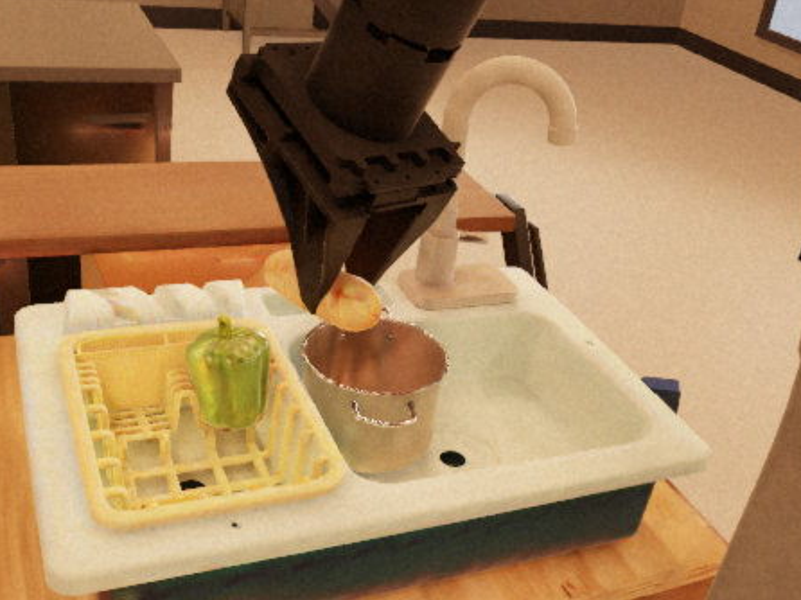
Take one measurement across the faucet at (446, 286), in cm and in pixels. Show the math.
True span ~ 8.8 cm
Edge pixels: (402, 290), (513, 282)
Apparent span = sqrt((513 - 402)**2 + (290 - 282)**2) = 111 px
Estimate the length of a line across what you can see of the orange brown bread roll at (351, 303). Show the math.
True span ~ 2.9 cm
Edge pixels: (328, 292), (379, 317)
Apparent span = sqrt((379 - 328)**2 + (317 - 292)**2) = 57 px
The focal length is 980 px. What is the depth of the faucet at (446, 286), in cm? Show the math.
Depth = focal length * true span / apparent span = 980 * 8.8 / 111 = 77.7 cm
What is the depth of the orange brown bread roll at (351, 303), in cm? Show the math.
Depth = focal length * true span / apparent span = 980 * 2.9 / 57 = 49.9 cm
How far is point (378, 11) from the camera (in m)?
0.416
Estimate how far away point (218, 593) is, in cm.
51.3
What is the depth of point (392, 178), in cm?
45.7
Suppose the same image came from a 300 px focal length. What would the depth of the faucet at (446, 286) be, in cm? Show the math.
Depth = focal length * true span / apparent span = 300 * 8.8 / 111 = 23.8 cm
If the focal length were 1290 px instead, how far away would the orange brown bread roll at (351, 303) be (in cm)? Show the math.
Depth = focal length * true span / apparent span = 1290 * 2.9 / 57 = 65.6 cm
